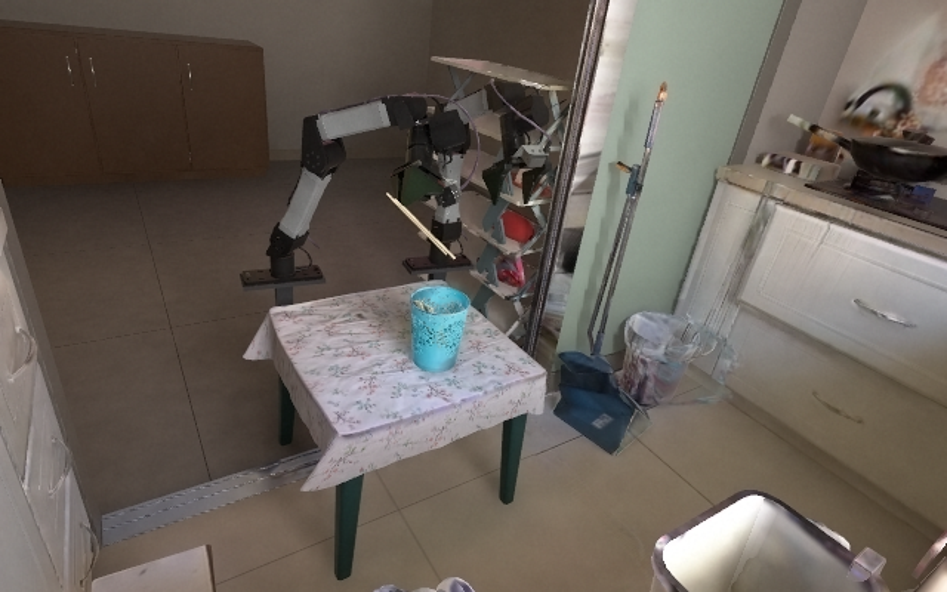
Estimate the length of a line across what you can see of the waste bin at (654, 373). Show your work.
True span ≈ 24.6 cm
Edges: (624, 334), (683, 375)
Span in pixels = √((683 - 624)² + (375 - 334)²) = 72 px
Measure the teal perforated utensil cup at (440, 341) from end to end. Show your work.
True span ≈ 19.2 cm
Edges: (440, 286), (440, 371)
Span in pixels = 371 - 286 = 85 px
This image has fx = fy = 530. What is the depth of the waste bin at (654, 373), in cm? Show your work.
Depth = focal length · true span / span in pixels = 530 · 24.6 / 72 = 181.1 cm
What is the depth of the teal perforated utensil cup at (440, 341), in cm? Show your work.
Depth = focal length · true span / span in pixels = 530 · 19.2 / 85 = 119.7 cm
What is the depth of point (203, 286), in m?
2.204
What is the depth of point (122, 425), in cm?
148.1
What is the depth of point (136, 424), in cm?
149.2
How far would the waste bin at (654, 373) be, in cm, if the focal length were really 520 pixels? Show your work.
Depth = focal length · true span / span in pixels = 520 · 24.6 / 72 = 177.7 cm
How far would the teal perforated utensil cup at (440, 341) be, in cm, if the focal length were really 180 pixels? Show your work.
Depth = focal length · true span / span in pixels = 180 · 19.2 / 85 = 40.7 cm
